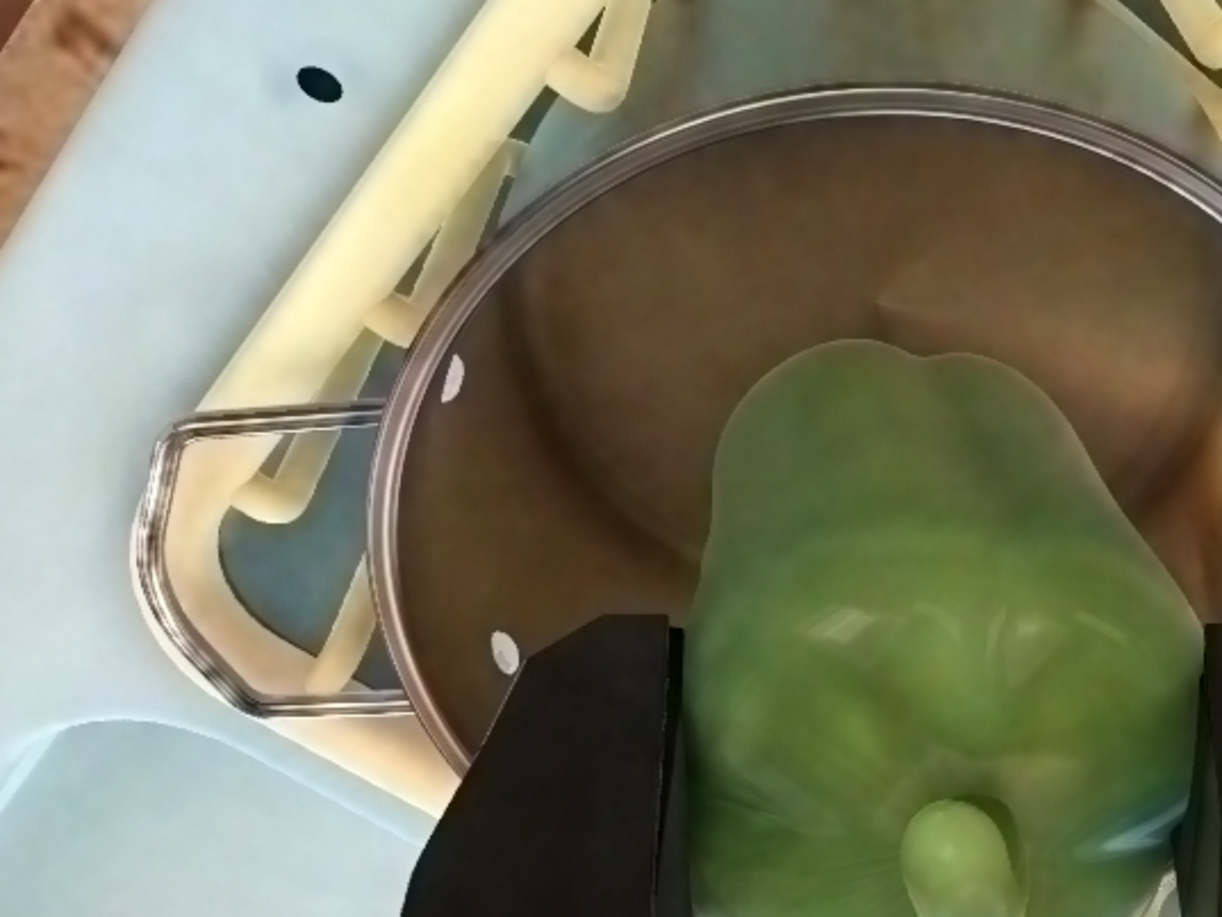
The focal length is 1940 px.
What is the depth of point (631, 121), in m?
0.179
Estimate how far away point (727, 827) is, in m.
0.151
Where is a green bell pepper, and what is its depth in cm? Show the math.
Location: (859, 554)
Edges: (685, 647), (1196, 707)
Apparent size = √((1196 − 685)² + (707 − 647)²) = 515 px
Real size ≈ 4.0 cm
Distance = focal length × real size ÷ apparent size = 1940 × 4.0 ÷ 515 = 15.1 cm
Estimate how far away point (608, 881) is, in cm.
12.8
